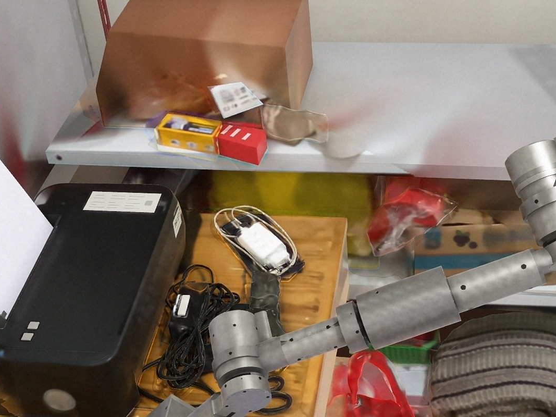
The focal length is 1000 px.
### Find the depth of the black printer seen at (78,340).
A: 8.2 feet B: 2.2 feet C: 4.2 feet
C

### Measure the black power adapter seen at (196,306) to the black printer seen at (78,340), straight line.
A: 0.3 feet B: 3.1 feet C: 0.7 feet D: 1.4 feet
C

### What's the camera depth reading for the white charger seen at (269,250)?
A: 5.0 feet B: 2.6 feet C: 1.3 feet
A

### Compared with the small red box seen at (250,139), is the spot at pixel (241,320) farther from the camera?
A: No B: Yes
A

### Who's farther from the camera here, the scissors seen at (267,411) or the spot at pixel (103,60)?
A: the spot at pixel (103,60) B: the scissors seen at (267,411)
A

### How much distance separates the camera from the black power adapter seen at (196,306)?
A: 4.7 feet B: 3.2 feet C: 2.2 feet
A

### Estimate the distance between the camera and the spot at pixel (356,395).
A: 1.4 feet B: 0.7 feet C: 5.6 feet D: 2.8 feet
C

